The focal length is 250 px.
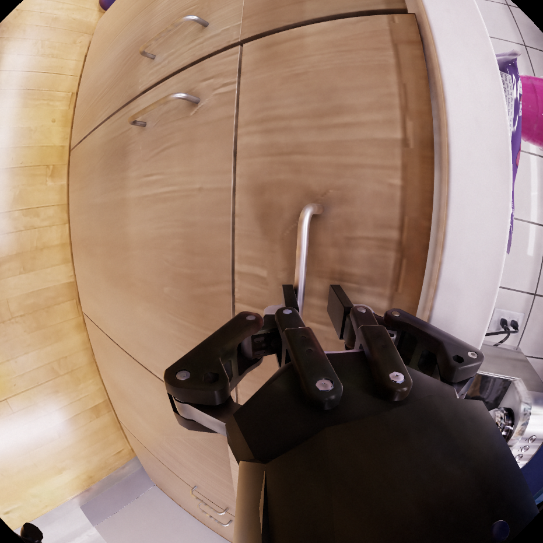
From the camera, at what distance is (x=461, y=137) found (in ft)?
0.291

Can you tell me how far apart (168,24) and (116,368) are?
0.677 meters

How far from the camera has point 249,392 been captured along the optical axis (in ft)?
0.815

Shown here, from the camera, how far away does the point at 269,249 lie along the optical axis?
7.80 inches

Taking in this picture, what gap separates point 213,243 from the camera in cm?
22.8

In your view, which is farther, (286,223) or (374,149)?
(286,223)

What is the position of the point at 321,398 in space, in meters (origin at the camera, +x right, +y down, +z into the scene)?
(0.015, 0.037, 0.066)

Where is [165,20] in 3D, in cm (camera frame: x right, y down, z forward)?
(-14.9, -35.8, 20.4)

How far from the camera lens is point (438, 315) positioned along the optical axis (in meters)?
0.115

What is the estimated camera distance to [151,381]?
38.2 centimetres

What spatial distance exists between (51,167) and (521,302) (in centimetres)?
141.0

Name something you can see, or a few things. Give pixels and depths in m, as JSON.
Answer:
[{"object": "cabinet door", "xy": [174, 482], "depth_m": 0.552}]

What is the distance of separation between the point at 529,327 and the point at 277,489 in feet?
3.002

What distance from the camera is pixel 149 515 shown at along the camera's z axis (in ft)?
1.990

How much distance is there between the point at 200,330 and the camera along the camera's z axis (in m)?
0.266

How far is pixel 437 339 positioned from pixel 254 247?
15.2 cm

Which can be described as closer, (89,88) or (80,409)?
(89,88)

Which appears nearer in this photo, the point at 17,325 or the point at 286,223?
the point at 286,223
